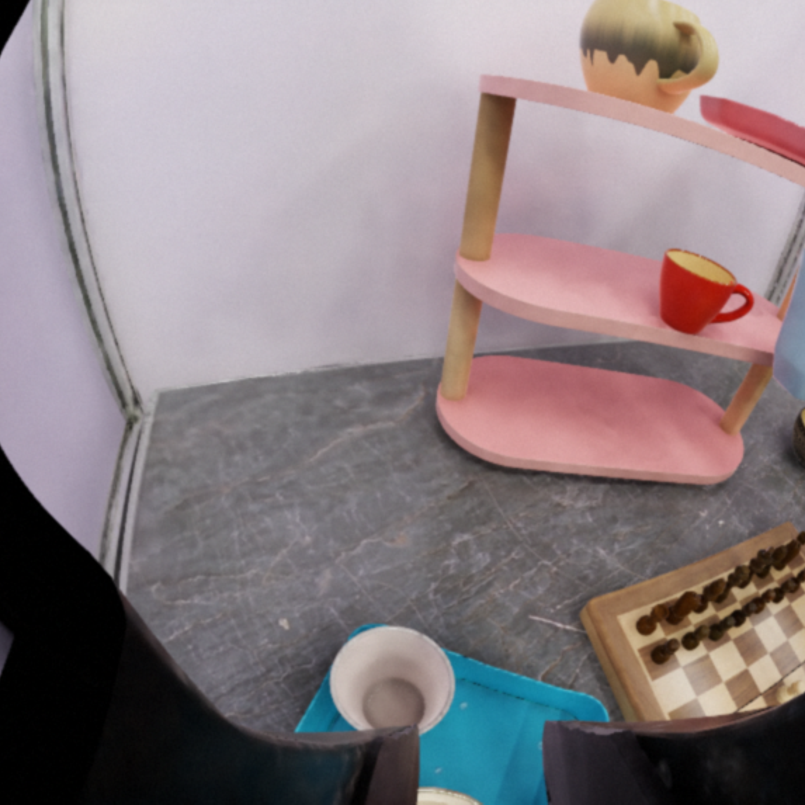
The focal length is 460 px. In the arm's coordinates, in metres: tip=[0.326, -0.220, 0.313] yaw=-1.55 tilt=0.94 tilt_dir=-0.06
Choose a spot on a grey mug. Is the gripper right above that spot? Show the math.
Grey mug: at (388, 668)
Where the gripper would land: (422, 774)
Error right in the image ≈ -0.027 m
Error up in the image ≈ 0.075 m
Image right, in the arm's axes = (cos(yaw), sin(yaw)) = (cos(-1.55), sin(-1.55)) = (0.021, -1.000)
Image up, in the arm's axes = (-sin(yaw), cos(yaw)) = (1.000, 0.021)
Move = error right * image right + error up * image up = -0.027 * (0.021, -1.000) + 0.075 * (1.000, 0.021) = (0.074, 0.029) m
Goal = tip + move = (0.326, -0.220) + (0.074, 0.029) = (0.400, -0.191) m
Distance to move = sqrt(0.074^2 + 0.029^2) = 0.079 m
Lined up (within 0.02 m)? 0.079 >= 0.02, so no
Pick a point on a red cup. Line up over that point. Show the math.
Red cup: at (682, 290)
Where the gripper would land: (422, 774)
Error right in the image ≈ 0.173 m
Error up in the image ≈ 0.280 m
Image right, in the arm's axes = (cos(yaw), sin(yaw)) = (cos(-1.55), sin(-1.55)) = (0.021, -1.000)
Image up, in the arm's axes = (-sin(yaw), cos(yaw)) = (1.000, 0.021)
Move = error right * image right + error up * image up = 0.173 * (0.021, -1.000) + 0.280 * (1.000, 0.021) = (0.284, -0.167) m
Goal = tip + move = (0.326, -0.220) + (0.284, -0.167) = (0.610, -0.387) m
Distance to move = sqrt(0.284^2 + (-0.167)^2) = 0.329 m
Already lined up (within 0.02 m)? 0.329 >= 0.02, so no
